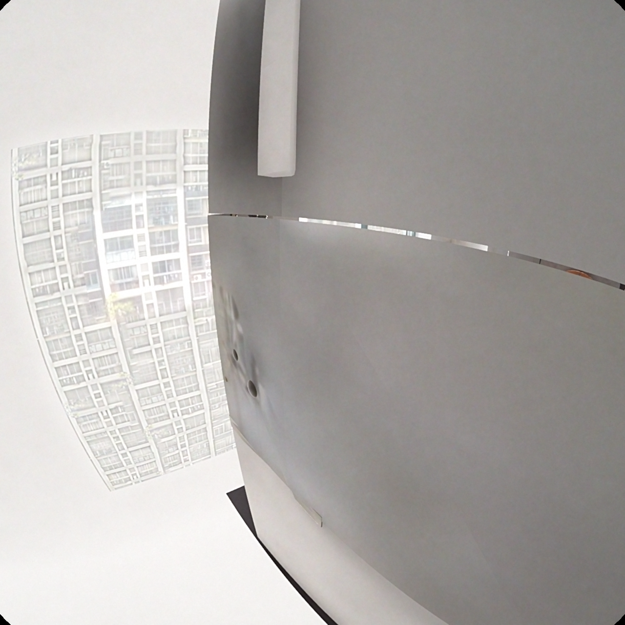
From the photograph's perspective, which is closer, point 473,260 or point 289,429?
point 473,260

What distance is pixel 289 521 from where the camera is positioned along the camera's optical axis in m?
0.753

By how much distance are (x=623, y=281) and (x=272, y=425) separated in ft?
2.141

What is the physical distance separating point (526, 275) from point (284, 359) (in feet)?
1.342

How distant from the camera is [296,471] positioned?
600 mm

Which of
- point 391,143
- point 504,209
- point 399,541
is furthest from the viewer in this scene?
point 399,541

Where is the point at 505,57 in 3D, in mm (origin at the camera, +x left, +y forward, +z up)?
(-157, 144, 208)

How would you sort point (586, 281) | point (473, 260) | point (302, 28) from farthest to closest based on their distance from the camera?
point (302, 28) > point (473, 260) > point (586, 281)

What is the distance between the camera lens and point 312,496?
0.572 m

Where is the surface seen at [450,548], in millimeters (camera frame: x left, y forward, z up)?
(-191, 291, -326)

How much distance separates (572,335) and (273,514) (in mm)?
1016

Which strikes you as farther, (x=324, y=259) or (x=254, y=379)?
(x=254, y=379)

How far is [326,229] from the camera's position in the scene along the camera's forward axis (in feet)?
1.196

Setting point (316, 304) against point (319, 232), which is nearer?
point (319, 232)

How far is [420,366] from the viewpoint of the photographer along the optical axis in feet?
0.973

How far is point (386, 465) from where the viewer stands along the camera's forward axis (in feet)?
1.204

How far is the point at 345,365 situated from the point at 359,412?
0.070m

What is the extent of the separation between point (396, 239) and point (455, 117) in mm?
134

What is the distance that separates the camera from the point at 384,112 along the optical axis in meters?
0.255

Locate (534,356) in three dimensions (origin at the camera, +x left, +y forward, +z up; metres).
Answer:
(-0.182, 0.197, -0.036)

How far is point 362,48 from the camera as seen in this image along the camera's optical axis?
0.244 metres

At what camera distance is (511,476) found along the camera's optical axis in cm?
22.2

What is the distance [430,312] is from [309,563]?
0.959 metres
